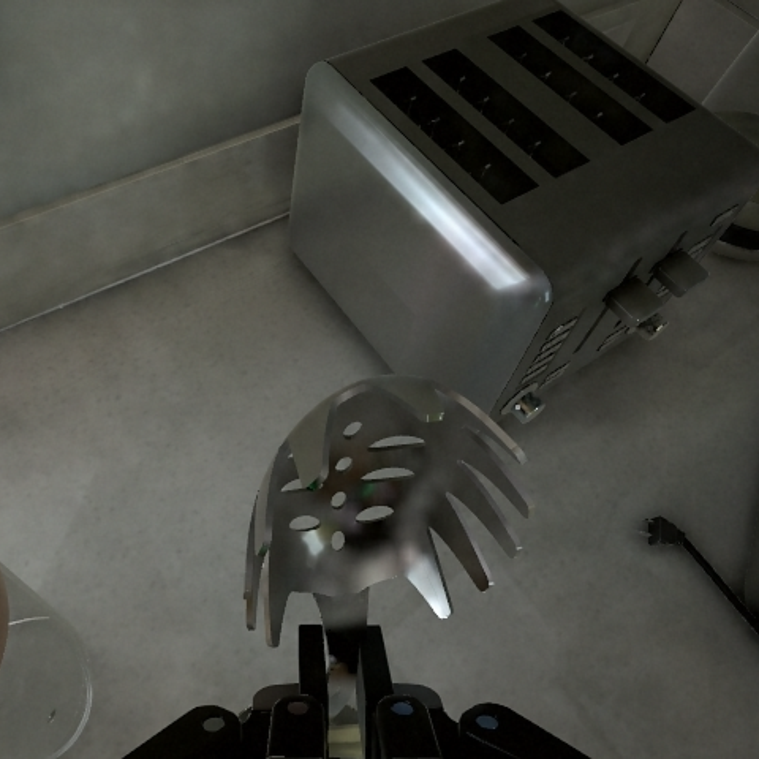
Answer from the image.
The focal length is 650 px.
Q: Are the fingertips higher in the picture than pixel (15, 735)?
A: Yes
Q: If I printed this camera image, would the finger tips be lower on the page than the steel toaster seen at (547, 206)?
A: Yes
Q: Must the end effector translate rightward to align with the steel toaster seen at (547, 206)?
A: Yes
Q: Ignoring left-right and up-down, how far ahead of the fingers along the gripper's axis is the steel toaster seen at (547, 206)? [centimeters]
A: About 23.4 cm
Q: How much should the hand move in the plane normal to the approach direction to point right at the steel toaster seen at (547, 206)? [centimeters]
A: 14.1 cm right, 16.6 cm up
